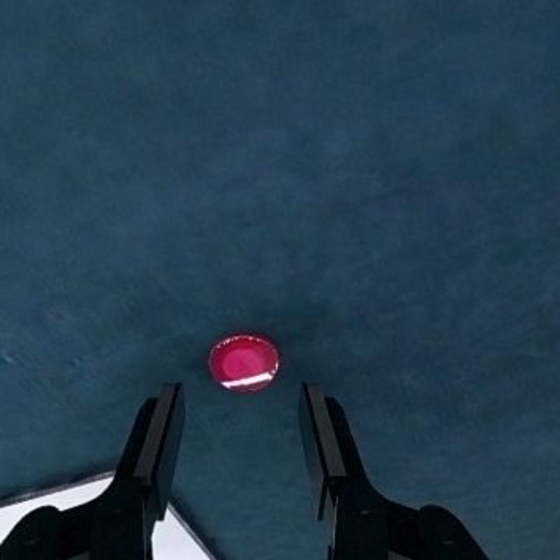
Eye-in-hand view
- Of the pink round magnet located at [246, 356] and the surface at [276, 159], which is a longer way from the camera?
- The pink round magnet located at [246, 356].
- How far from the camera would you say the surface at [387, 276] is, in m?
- That's 0.132 meters.
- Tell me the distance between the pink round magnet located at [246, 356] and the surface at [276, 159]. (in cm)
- approx 8.0 centimeters
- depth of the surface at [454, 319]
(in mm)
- Somewhere near 146 millimeters.
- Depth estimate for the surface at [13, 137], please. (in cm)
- About 9.2 centimeters.
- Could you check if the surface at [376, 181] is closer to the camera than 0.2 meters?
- Yep.
